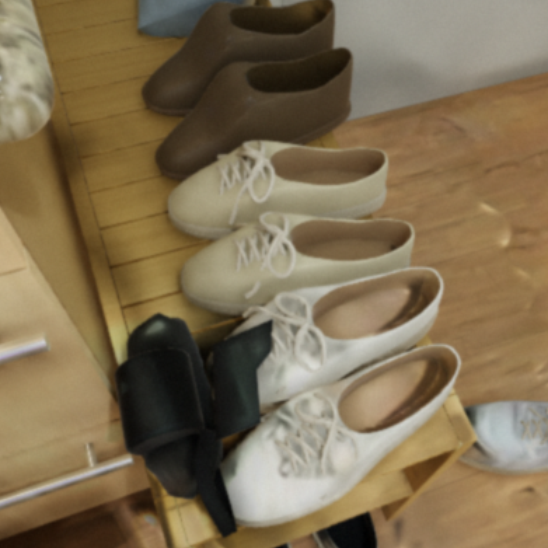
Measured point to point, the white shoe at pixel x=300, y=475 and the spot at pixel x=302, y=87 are 0.425m apart.
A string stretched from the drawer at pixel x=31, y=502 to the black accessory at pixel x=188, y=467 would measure 0.357m.
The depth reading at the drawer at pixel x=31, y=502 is 0.792m.
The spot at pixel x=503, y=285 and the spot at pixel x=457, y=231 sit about 0.130m from each other.
